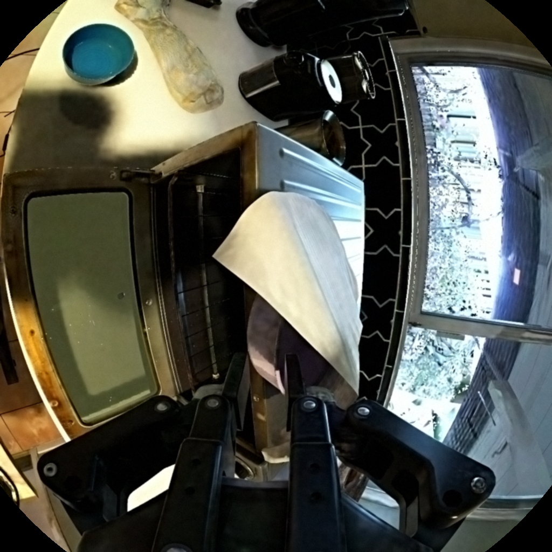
how far between the coffee grinder seen at x=276, y=92 and the white cloth seen at x=263, y=250
Tell me briefly.
=> The distance is about 49.6 centimeters.
Check which of the blue bowl seen at x=101, y=70 and the surface at x=414, y=230 is farther from the camera. Tell me briefly.
=> The surface at x=414, y=230 is further.
How far is the coffee grinder seen at x=276, y=92 from me, looking through this camera? Tell me briefly.
=> About 41.8 centimeters from the camera.
Work out whether the surface at x=225, y=245 or the surface at x=99, y=157 is the more distant one. Tell me briefly.
=> The surface at x=99, y=157 is further away.
Is the white cloth seen at x=263, y=250 more remote from the camera than the surface at x=155, y=344? (yes/no)
=> No.
Give the range difference of the surface at x=423, y=169 relative to the surface at x=48, y=365. Tell me briefly.
=> Looks like 30.7 centimeters.
How far is the blue bowl seen at x=101, y=70 located from the surface at x=532, y=340? Tell me briefly.
=> It's about 106.6 centimeters.
